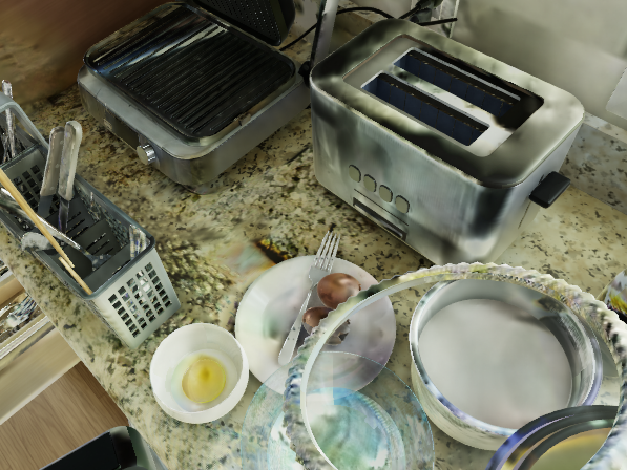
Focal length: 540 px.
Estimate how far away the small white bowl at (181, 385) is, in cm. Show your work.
Actual size ≈ 11.3 cm
Opposite edges: (162, 409), (234, 337)
Size in the image = √((234 − 162)² + (409 − 337)²) = 102 px
Distance = focal length × actual size ÷ size in the image = 540 × 11.3 ÷ 102 = 59.8 cm
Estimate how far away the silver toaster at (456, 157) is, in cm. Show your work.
Actual size ≈ 28.8 cm
Opposite edges: (310, 91), (553, 202)
Size in the image = √((553 − 310)² + (202 − 91)²) = 267 px
Distance = focal length × actual size ÷ size in the image = 540 × 28.8 ÷ 267 = 58.2 cm
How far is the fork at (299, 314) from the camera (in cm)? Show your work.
Actual size ≈ 17.9 cm
Opposite edges: (278, 362), (337, 232)
Size in the image = √((337 − 278)² + (362 − 232)²) = 143 px
Distance = focal length × actual size ÷ size in the image = 540 × 17.9 ÷ 143 = 67.6 cm
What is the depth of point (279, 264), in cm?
69.3
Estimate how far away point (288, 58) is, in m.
0.82
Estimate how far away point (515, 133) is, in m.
0.55
